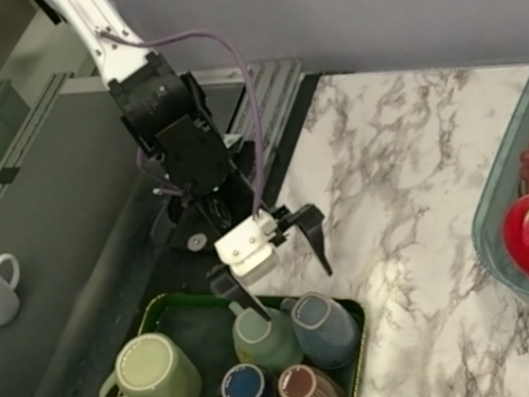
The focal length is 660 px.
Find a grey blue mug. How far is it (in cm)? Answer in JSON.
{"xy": [334, 324], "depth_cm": 72.8}
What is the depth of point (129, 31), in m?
0.681
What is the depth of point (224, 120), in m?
1.110
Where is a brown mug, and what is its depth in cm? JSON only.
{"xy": [306, 387], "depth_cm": 68.5}
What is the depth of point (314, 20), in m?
1.030
